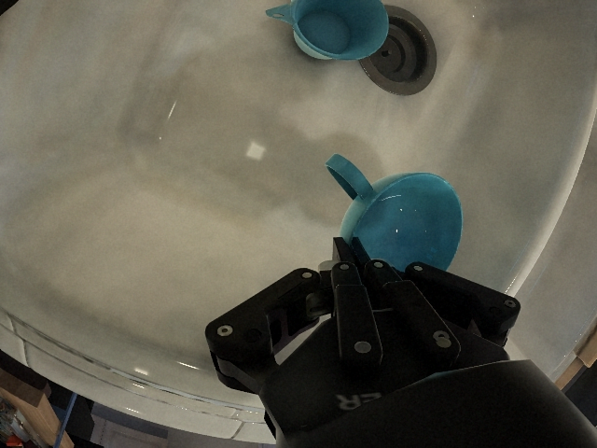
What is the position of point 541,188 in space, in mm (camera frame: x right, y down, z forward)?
(211, -31, 171)

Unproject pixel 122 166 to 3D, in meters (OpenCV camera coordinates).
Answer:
(-0.167, -0.054, 0.220)

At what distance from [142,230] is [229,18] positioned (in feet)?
0.721

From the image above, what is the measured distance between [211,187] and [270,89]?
11.8 centimetres

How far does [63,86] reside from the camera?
106mm

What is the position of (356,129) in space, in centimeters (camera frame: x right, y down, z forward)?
(6.5, -10.5, 28.8)

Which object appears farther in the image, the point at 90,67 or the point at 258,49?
the point at 258,49

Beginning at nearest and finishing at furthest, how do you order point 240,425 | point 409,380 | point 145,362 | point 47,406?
1. point 409,380
2. point 145,362
3. point 240,425
4. point 47,406

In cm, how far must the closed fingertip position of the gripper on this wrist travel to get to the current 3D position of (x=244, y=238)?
11.4

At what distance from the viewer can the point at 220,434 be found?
0.146 m

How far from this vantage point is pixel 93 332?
0.100 meters

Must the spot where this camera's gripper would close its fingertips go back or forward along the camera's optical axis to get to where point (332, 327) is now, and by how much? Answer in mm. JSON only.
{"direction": "back", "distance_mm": 83}

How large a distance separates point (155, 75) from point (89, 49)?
106 millimetres

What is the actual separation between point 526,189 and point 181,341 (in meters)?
0.285

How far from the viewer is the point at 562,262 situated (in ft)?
1.238

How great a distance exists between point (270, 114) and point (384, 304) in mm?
226

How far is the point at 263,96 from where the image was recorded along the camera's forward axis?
0.842 feet

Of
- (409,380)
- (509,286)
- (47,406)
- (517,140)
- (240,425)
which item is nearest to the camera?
(409,380)

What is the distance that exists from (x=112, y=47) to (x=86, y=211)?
4.62 inches

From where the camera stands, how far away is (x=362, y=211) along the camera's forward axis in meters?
0.152

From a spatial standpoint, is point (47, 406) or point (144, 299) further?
point (47, 406)

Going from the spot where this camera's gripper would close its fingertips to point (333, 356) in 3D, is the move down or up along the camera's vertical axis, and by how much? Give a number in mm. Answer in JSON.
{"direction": "down", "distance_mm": 23}

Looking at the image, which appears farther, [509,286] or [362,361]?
[509,286]

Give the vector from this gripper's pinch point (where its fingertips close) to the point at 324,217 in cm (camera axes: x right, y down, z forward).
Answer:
(0.1, -2.4, 14.5)

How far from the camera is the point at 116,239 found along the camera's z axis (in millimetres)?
154

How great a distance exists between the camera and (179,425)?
136mm

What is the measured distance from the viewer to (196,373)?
11.8 centimetres
